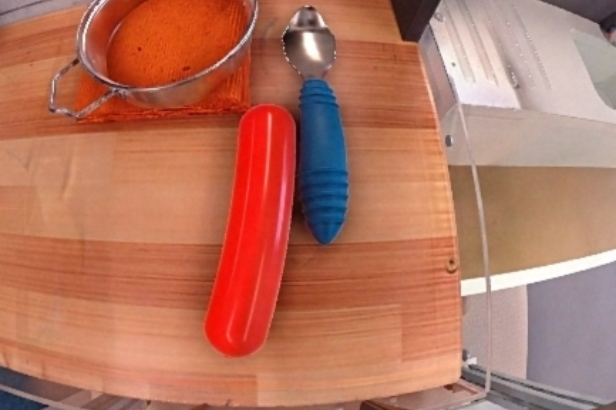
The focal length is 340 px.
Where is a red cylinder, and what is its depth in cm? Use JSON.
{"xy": [234, 299], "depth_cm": 12.2}
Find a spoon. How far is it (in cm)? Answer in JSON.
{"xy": [322, 202], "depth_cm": 14.7}
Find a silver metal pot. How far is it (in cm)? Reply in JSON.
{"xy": [100, 13], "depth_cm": 16.2}
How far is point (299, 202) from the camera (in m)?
0.160
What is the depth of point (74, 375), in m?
0.133
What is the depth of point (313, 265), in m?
0.151
